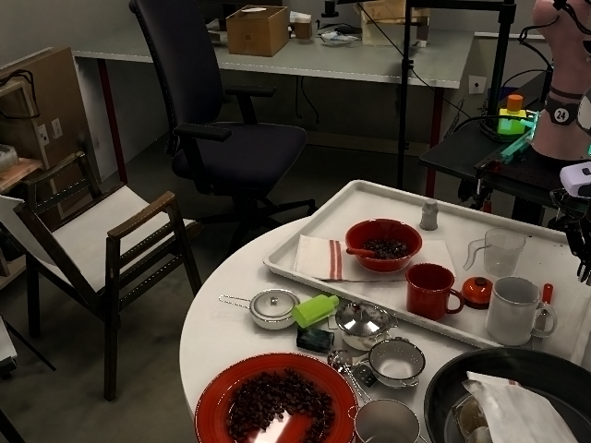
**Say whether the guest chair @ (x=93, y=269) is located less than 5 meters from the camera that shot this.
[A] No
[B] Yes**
[B]

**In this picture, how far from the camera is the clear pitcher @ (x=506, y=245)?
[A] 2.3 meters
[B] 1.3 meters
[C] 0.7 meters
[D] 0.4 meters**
[B]

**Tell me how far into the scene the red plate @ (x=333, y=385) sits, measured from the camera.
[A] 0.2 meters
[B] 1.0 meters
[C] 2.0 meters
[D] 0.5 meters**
[B]

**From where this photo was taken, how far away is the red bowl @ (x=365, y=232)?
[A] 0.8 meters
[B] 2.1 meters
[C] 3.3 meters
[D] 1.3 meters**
[D]

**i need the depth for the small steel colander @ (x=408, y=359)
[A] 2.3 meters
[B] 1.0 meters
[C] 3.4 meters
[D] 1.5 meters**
[B]

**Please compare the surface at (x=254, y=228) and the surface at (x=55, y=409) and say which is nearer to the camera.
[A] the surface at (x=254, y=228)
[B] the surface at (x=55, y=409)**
[B]

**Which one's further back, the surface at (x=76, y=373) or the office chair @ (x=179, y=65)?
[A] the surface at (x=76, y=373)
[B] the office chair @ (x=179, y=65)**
[B]

